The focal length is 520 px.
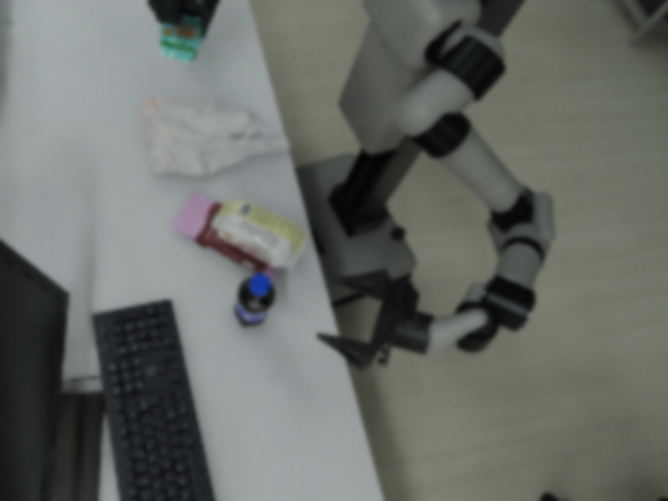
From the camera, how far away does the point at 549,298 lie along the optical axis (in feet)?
6.646

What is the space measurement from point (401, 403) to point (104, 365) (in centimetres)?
110.9

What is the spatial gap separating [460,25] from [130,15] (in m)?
0.750

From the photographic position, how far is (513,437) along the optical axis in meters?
1.765

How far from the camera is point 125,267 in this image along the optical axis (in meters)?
0.899

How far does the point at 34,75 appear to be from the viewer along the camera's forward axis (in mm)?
1016

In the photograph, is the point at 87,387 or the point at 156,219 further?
the point at 156,219

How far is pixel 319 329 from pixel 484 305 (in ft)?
1.014

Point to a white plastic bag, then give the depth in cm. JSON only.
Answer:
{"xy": [190, 133], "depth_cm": 100.2}

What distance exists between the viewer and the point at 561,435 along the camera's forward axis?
5.946 feet

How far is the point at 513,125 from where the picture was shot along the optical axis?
2361mm

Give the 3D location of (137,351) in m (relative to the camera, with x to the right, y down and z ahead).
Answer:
(-0.326, 0.164, 0.825)

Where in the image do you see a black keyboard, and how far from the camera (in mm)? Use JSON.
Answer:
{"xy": [178, 475], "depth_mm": 769}

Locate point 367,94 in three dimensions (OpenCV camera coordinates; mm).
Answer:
(62, -331, 1123)

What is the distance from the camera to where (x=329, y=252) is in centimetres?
165.5

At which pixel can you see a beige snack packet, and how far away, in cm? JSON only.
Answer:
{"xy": [274, 238], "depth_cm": 89.7}

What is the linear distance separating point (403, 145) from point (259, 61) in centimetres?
40.3

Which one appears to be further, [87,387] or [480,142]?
[480,142]

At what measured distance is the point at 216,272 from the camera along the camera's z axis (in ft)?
3.092
